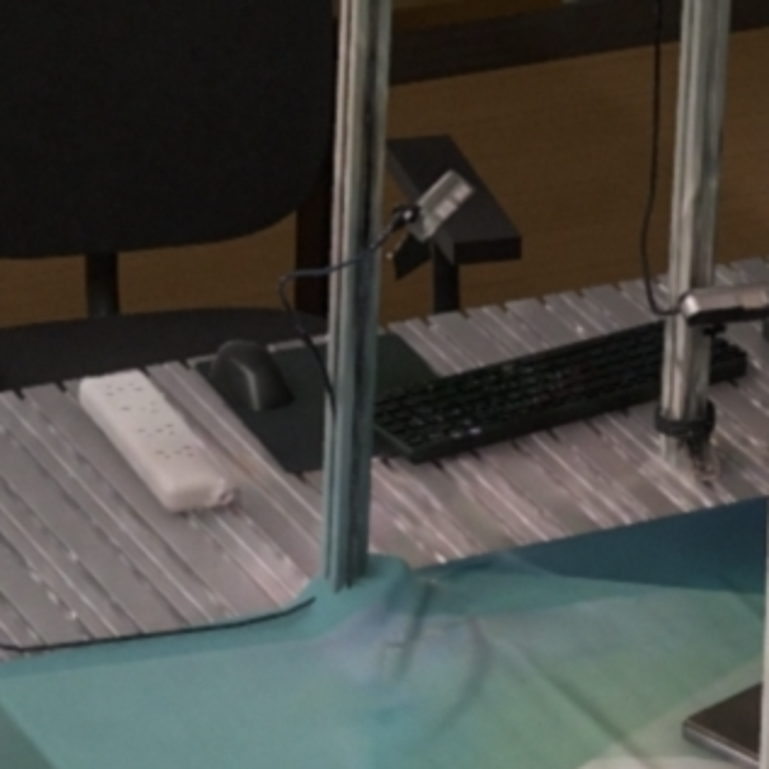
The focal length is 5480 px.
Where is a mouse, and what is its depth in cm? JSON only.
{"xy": [231, 372], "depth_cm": 486.7}
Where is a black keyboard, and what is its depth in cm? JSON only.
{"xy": [406, 430], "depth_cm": 479.2}
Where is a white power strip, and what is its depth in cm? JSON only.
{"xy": [171, 479], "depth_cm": 466.5}
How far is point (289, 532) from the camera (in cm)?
464.8
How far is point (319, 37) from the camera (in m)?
5.581
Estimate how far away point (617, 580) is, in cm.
459.1
